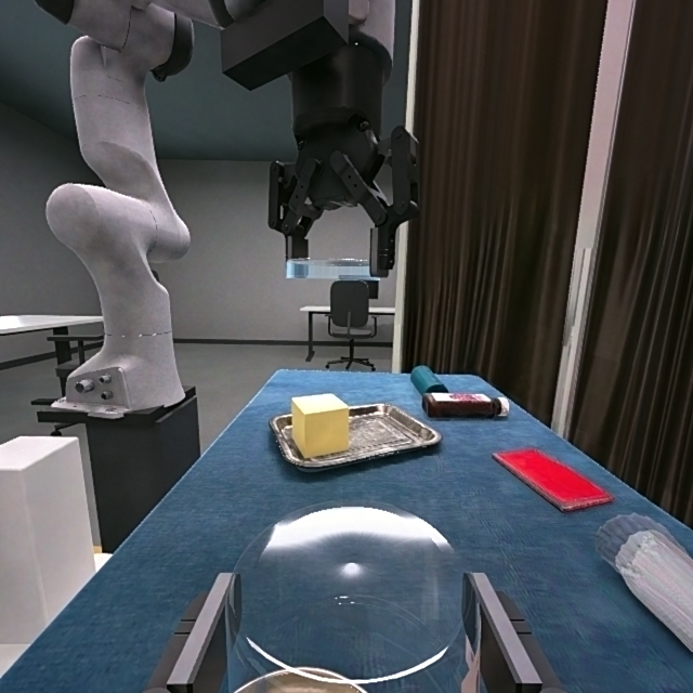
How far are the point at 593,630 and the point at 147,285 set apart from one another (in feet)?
2.346

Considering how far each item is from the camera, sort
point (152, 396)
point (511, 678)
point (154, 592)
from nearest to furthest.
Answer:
1. point (511, 678)
2. point (154, 592)
3. point (152, 396)

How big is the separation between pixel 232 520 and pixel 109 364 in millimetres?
418

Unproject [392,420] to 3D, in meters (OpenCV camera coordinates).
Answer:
(0.087, 0.140, 0.603)

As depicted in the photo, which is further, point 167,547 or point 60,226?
point 60,226

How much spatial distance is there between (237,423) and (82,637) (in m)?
0.362

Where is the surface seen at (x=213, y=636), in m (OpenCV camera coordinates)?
(-0.039, 0.085, 0.094)

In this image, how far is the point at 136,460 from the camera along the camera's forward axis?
1.967 feet

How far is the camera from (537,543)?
31.5cm

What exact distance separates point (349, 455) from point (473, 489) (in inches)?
6.79

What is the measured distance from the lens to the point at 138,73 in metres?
0.541

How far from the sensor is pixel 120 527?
2.051 ft

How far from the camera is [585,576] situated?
0.279 meters

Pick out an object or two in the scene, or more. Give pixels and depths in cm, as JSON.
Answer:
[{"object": "silver rectangular tray", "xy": [396, 432], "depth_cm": 55.1}, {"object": "teal cylinder", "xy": [434, 386], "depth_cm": 69.7}, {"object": "dark brown bottle", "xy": [458, 404], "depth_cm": 60.9}, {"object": "red flat box", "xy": [525, 467], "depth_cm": 44.1}, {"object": "yellow cube", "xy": [330, 423], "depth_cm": 46.7}]

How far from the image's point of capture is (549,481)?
1.340ft

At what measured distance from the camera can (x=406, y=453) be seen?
1.595 feet

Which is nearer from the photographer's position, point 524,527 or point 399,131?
point 399,131

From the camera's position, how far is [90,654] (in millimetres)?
213
